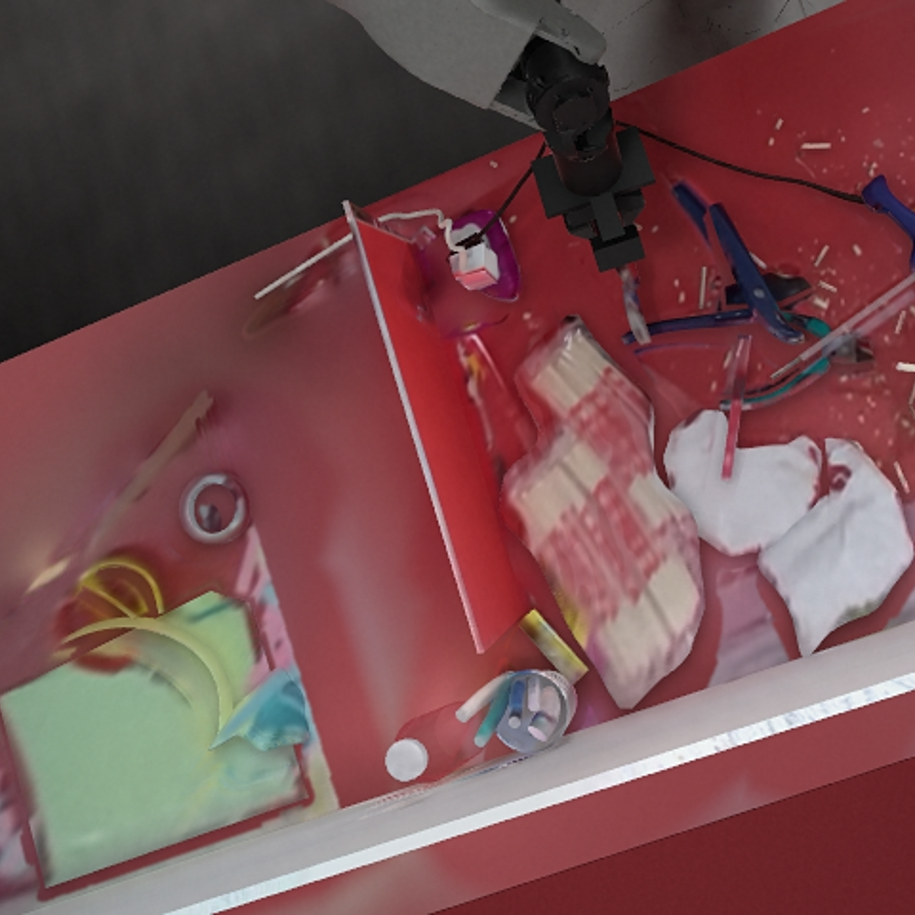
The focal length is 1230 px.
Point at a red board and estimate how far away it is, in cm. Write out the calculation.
Position in the image: (401, 267)
Opposite edges: (376, 219), (502, 634)
Size in the image = sqrt((502 - 376)^2 + (634 - 219)^2) = 434 px
True size: about 42.7 cm
Depth = focal length * true size / size in the image = 1230 * 42.7 / 434 = 121.0 cm
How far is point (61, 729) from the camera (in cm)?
133.2
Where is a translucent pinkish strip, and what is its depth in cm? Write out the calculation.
Position in the image: (742, 365)
Opposite edges: (727, 479), (745, 333)
Size in the image = sqrt((745 - 727)^2 + (479 - 333)^2) = 147 px
True size: about 14.7 cm
Depth = focal length * true size / size in the image = 1230 * 14.7 / 147 = 123.0 cm
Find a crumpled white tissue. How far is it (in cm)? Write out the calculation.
Position in the image: (849, 530)
Opposite edges: (795, 626), (883, 475)
Size in the image = sqrt((883 - 795)^2 + (626 - 475)^2) = 175 px
True size: about 16.8 cm
Depth = focal length * true size / size in the image = 1230 * 16.8 / 175 = 118.1 cm
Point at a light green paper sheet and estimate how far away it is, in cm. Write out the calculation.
Position in the image: (90, 732)
Opposite edges: (108, 640), (178, 842)
Size in the image = sqrt((178 - 108)^2 + (842 - 640)^2) = 214 px
True size: about 22.6 cm
Depth = focal length * true size / size in the image = 1230 * 22.6 / 214 = 129.9 cm
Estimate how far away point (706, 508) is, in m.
1.206
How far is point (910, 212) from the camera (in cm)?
118.1
